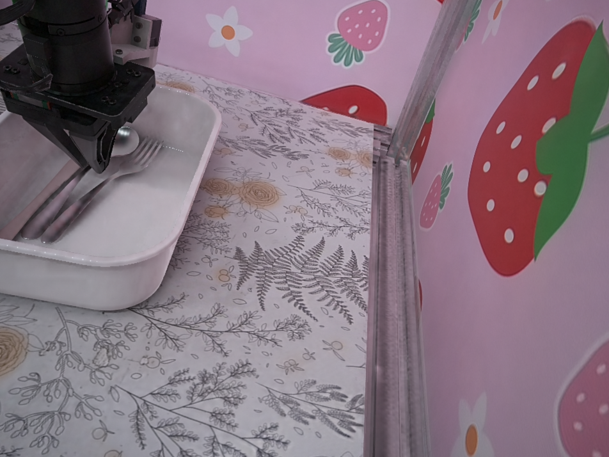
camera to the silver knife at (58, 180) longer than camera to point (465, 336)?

Yes

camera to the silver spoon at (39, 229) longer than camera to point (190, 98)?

No

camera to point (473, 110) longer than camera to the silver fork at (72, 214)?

Yes

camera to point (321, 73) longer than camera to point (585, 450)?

Yes

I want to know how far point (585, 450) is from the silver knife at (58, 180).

43.0 cm

